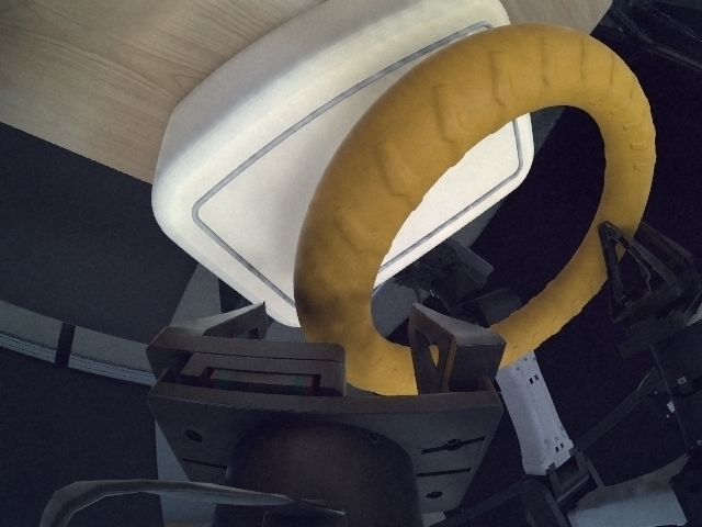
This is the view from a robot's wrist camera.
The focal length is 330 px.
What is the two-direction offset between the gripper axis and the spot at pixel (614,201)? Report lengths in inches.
Right: 8.2 inches, then up: 2.6 inches.
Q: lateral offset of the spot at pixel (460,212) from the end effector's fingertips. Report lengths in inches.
Right: 3.3 inches.
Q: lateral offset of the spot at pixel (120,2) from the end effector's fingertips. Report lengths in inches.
Left: 6.8 inches.
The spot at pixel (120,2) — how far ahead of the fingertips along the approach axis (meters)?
About 0.063 meters.
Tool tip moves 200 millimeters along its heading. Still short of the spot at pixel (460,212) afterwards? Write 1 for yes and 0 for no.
0
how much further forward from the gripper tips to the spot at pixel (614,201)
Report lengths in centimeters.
About 3.9 centimeters.
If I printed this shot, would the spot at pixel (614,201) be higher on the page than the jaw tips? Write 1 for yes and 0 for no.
1.
